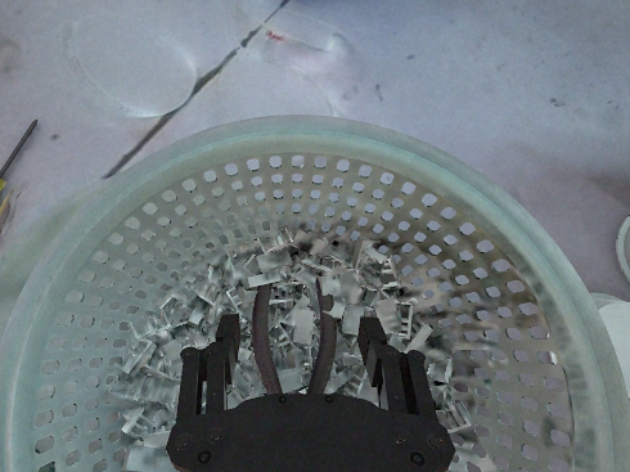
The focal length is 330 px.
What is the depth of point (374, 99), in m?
0.257
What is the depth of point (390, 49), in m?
0.264
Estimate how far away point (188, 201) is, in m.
0.169
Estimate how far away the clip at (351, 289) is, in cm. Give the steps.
Actual size ≈ 2.0 cm
Edge pixels: (346, 271), (355, 303)
Apparent size = √((355 - 346)² + (303 - 271)²) = 33 px
Distance = focal length × actual size / apparent size = 330 × 2.0 / 33 = 20.0 cm
